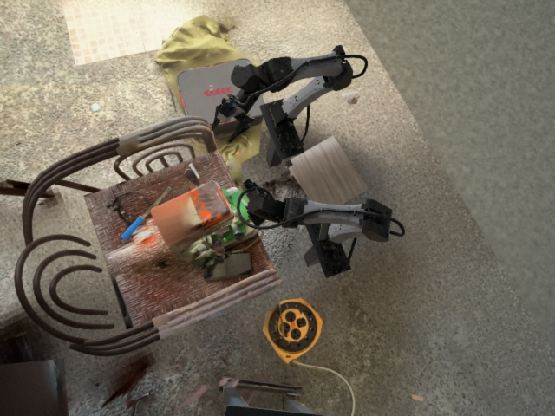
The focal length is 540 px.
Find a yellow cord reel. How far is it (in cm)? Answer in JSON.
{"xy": [304, 327], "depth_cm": 211.5}
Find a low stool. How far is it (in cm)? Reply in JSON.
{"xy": [316, 175], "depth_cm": 216.1}
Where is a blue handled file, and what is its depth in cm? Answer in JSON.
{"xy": [160, 197], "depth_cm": 188.2}
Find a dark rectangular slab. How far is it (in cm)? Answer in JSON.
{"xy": [245, 266], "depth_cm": 185.2}
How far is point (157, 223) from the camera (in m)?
1.537
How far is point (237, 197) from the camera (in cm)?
182.8
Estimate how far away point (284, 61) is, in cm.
153.2
